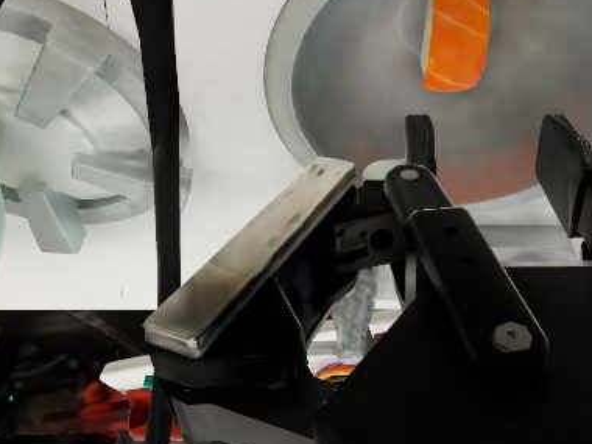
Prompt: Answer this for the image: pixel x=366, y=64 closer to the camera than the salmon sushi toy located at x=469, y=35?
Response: No.

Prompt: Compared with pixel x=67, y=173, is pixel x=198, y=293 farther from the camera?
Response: No.

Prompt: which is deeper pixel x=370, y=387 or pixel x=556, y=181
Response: pixel x=556, y=181

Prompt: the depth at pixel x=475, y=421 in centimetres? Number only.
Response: 7.1

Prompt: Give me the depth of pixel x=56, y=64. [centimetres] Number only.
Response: 19.8

